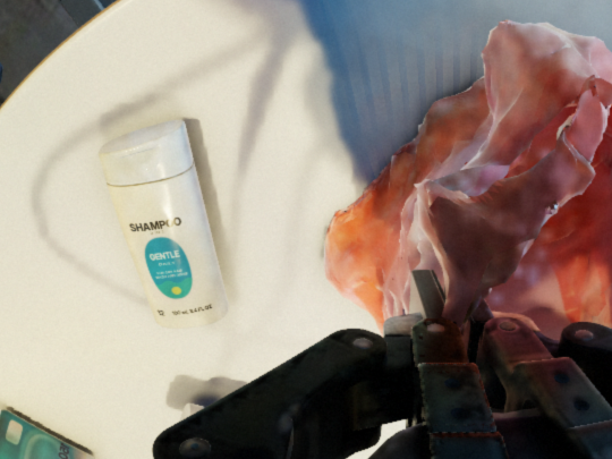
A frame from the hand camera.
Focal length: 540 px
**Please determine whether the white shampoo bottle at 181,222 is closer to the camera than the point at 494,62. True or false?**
false

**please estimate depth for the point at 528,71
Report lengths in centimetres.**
Looks like 14.6 cm.

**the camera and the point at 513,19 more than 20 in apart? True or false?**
false

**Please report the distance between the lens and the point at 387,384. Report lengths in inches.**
Roughly 4.6 in.

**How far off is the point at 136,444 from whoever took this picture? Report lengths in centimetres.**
It's about 40.3 cm away.

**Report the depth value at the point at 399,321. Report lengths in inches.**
5.4 in, roughly.

